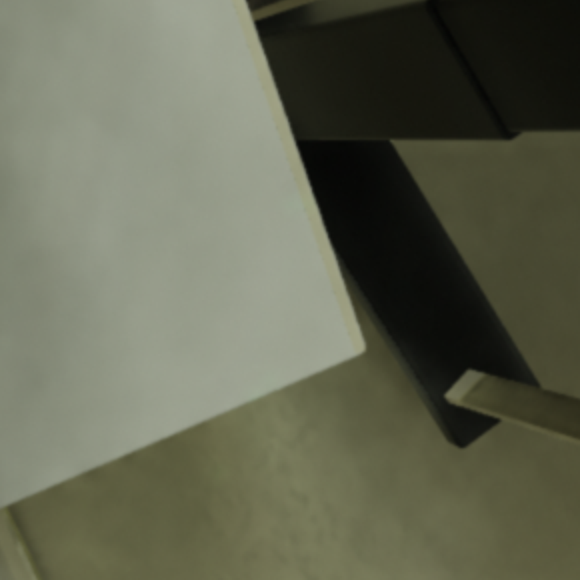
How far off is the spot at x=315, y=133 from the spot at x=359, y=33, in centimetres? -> 19.5 cm
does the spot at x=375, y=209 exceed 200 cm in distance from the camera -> no
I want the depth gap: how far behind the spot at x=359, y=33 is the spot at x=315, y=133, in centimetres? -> 19.1 cm
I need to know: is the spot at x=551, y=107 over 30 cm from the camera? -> yes
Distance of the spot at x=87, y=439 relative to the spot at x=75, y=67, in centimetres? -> 9.9 cm
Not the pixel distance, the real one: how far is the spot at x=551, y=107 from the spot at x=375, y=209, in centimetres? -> 43.0 cm
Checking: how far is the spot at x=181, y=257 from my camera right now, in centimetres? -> 41.6 cm
